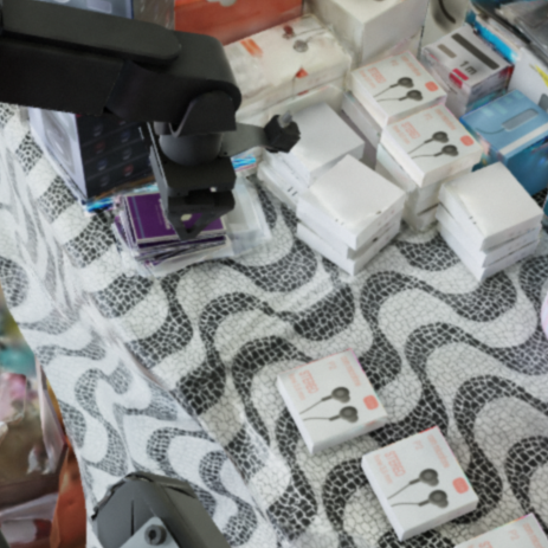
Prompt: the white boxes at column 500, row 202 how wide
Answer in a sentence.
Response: In reality, the white boxes at column 500, row 202 is 7.7 centimetres wide.

